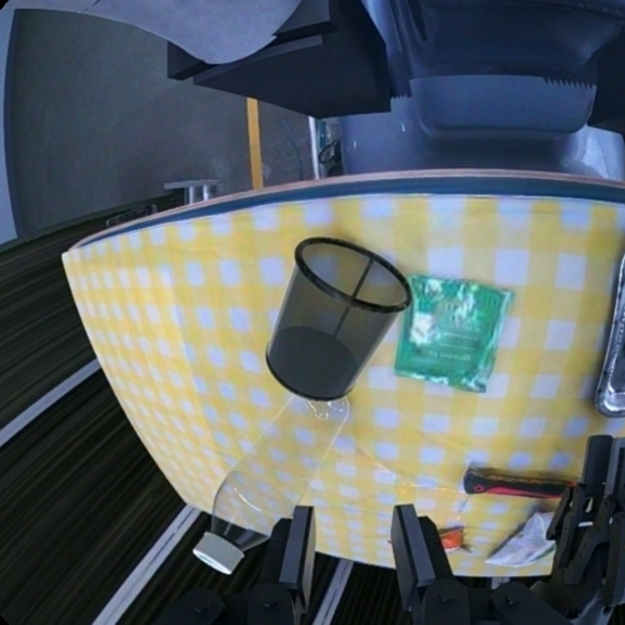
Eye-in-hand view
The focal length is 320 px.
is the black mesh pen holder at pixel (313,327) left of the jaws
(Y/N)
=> Y.
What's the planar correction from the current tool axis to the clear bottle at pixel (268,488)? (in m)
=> It's 0.056 metres to the left and 0.058 metres down in the gripper's frame.
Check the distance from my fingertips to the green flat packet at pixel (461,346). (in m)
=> 0.194 metres away.
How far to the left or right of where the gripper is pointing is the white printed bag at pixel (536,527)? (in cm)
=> About 26.0 centimetres to the right.
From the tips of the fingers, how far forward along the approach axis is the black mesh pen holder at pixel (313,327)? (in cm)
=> Something like 11.2 centimetres.
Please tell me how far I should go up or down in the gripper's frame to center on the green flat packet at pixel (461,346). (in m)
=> The up/down move of the end effector in its own frame that lines it up with the green flat packet at pixel (461,346) is 0.024 metres up.
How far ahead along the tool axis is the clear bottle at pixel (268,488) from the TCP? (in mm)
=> Around 87 millimetres to go.
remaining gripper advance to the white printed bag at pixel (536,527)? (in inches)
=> 6.5 inches forward.
